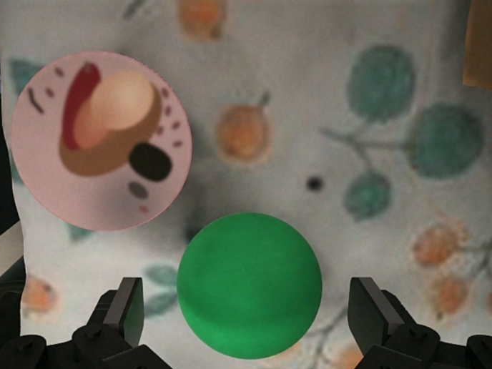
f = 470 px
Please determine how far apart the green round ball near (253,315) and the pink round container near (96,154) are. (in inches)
3.1 in.
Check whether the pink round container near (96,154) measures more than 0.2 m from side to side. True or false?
False.
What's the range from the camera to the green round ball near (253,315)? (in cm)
16.9 cm.
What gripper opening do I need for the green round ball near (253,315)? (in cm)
5.7 cm.
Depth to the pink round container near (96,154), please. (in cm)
16.0 cm.
